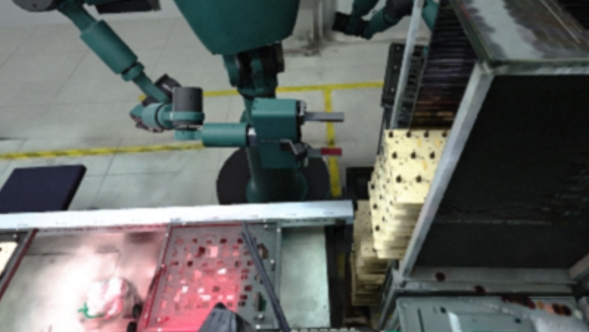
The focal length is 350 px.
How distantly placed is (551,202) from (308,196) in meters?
0.95

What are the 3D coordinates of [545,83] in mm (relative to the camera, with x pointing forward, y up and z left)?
(376, 92, -276)

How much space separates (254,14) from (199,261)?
0.56 meters

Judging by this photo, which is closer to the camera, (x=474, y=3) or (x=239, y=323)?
(x=474, y=3)

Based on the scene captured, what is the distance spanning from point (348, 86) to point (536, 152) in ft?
6.08

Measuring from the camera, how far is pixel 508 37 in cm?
36.0

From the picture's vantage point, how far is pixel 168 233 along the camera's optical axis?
0.84m

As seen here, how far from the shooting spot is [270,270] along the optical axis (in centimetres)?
78.2

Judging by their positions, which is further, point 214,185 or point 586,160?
point 214,185

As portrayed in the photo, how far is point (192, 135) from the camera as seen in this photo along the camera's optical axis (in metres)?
0.65

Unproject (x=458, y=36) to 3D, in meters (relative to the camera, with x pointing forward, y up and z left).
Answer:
(0.521, 0.200, -0.252)

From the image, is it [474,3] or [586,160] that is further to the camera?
[586,160]

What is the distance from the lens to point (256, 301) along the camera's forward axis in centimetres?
81.7

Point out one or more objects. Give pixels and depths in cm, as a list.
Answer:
- metal conveyor rails [321, 208]: 86.3 cm
- dark grey carrier tray [226, 229]: 84.8 cm

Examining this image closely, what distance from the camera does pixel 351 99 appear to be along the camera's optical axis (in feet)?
7.13

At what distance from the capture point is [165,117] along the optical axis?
28.32 inches

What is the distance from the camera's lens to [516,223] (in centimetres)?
61.4

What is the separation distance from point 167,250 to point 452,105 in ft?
2.22
